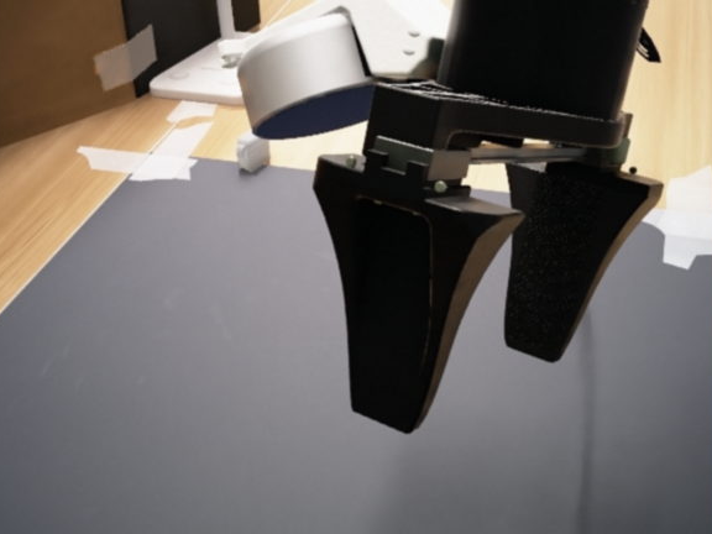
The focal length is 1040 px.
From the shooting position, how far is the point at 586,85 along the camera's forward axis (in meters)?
0.295

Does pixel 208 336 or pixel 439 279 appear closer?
pixel 439 279

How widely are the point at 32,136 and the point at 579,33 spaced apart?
1.962 feet

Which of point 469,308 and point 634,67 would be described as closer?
point 469,308

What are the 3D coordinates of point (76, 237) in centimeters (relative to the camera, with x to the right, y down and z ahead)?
(-18.2, -1.9, 67.7)

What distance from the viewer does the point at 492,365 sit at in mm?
559

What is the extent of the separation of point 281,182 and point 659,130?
0.289 m

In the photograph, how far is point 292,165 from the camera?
75.3cm

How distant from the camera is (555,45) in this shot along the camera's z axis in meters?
0.290

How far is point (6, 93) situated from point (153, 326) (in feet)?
0.917

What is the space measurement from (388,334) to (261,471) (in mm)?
229

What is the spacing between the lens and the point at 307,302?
61.1cm

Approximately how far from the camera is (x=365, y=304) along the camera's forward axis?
0.292 m

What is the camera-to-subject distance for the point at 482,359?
1.850 ft

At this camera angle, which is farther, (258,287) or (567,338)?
(258,287)

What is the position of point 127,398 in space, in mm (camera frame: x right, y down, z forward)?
(-119, 69, 544)

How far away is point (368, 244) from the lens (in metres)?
0.286
